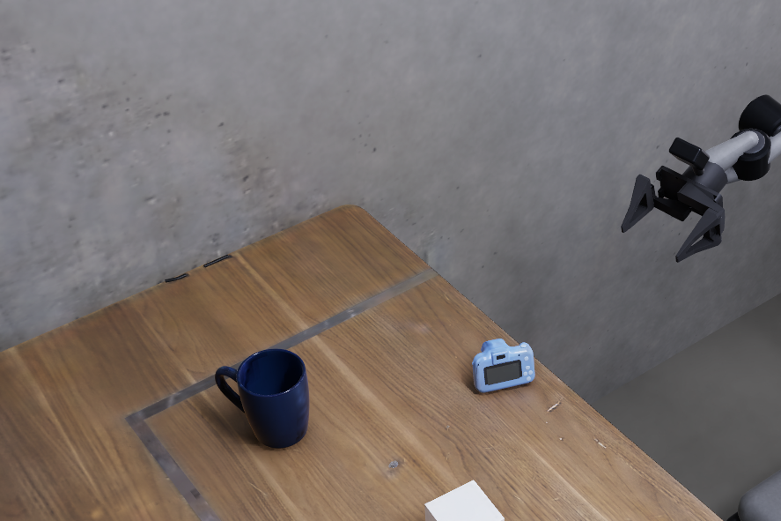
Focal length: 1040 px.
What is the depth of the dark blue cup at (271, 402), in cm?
130.3
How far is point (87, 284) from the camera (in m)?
1.455
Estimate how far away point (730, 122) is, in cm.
222.6
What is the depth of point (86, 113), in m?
1.312
